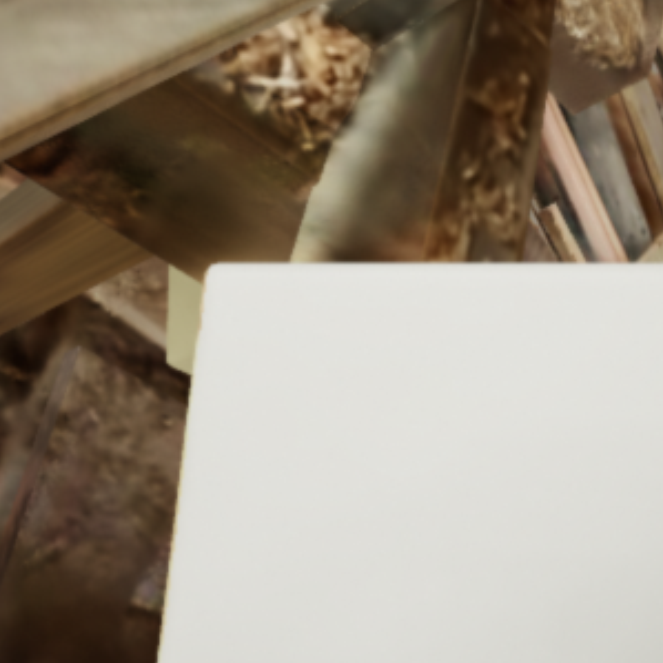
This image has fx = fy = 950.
Calculate the distance from the wooden board at (3, 58) to the spot at (650, 626).
16.5 cm

Depth of the wooden board at (3, 58) from the viewer?
18.9 cm

Tell me if the spot at (435, 276) is beyond 3.8 cm from the camera. Reply YES or NO.
YES

How far is the spot at (657, 340) from where the picture was taken?
7.4 cm

